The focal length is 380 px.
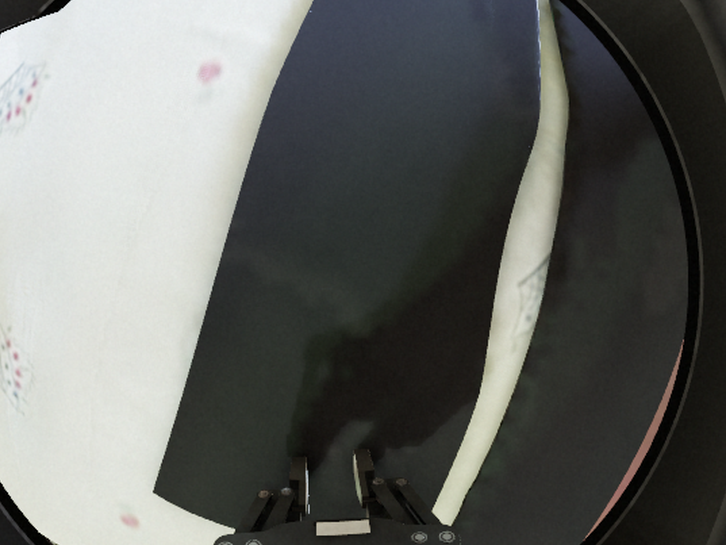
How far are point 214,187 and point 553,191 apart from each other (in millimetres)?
180

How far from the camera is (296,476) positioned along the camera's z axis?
16.5 cm

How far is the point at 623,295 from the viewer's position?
194 mm

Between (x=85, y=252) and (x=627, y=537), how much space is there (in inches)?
8.89

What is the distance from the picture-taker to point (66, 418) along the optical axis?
173 millimetres

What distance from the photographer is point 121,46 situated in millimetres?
159

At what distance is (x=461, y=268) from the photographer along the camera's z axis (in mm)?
181

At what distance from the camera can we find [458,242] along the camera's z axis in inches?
7.09

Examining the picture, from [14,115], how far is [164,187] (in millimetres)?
132

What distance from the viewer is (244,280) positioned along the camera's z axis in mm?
171

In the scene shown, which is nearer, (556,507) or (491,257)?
(491,257)

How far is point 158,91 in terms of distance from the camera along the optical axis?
0.165m

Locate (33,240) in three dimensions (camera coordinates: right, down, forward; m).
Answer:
(-0.192, -0.015, 0.164)

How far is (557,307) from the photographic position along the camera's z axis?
189 mm

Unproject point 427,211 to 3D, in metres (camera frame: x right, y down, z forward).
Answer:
(0.031, -0.028, 0.177)

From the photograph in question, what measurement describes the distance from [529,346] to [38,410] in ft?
0.977

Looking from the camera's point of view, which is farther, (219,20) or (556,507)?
(556,507)

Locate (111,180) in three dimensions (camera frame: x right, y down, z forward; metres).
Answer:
(-0.132, -0.047, 0.167)

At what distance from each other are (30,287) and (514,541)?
0.348 meters

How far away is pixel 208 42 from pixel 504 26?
16.4 cm
